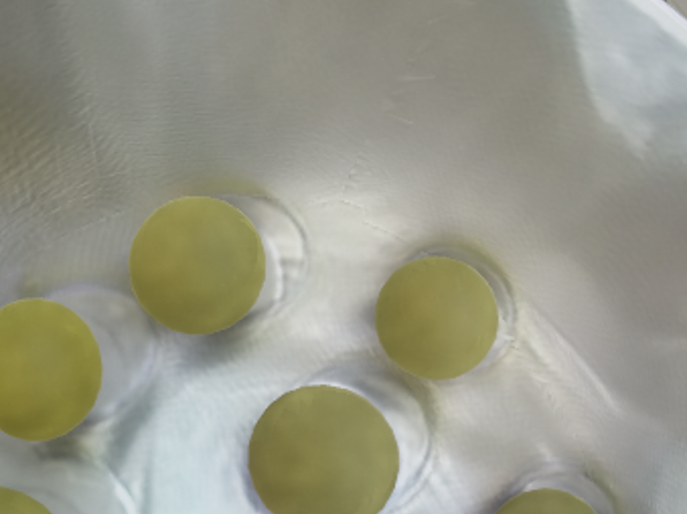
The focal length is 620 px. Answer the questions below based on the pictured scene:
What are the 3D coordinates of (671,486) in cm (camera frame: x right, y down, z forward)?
(8.6, 6.0, 14.0)

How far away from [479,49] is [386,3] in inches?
0.96

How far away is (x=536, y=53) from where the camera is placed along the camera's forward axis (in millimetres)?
135

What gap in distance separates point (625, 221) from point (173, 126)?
116 mm

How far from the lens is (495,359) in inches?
7.03

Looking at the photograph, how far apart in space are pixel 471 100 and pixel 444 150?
17mm

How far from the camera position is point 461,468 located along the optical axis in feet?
0.54

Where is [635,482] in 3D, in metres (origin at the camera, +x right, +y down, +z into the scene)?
(0.081, 0.062, 0.152)

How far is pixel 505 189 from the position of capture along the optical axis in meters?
0.16

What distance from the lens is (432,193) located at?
172 mm

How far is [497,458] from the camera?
6.65 inches

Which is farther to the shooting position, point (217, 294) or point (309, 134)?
point (309, 134)

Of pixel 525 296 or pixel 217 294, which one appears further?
pixel 525 296

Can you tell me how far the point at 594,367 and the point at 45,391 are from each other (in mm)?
142

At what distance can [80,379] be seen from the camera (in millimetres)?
126

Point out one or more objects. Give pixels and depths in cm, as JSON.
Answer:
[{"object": "olive-yellow ball", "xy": [438, 310], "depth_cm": 15.1}]

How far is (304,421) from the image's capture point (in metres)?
0.13
